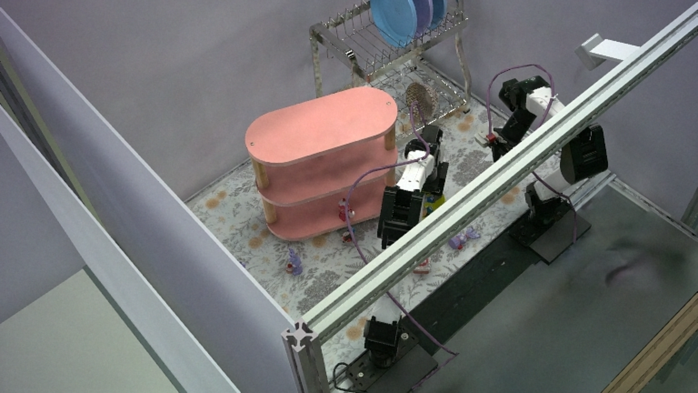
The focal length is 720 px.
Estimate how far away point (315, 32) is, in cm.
204.7
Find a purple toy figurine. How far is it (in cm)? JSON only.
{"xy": [290, 268], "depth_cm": 199.5}
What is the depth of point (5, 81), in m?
1.585
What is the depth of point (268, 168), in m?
1.987
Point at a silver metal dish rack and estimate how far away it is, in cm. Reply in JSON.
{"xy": [348, 56], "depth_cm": 192.4}
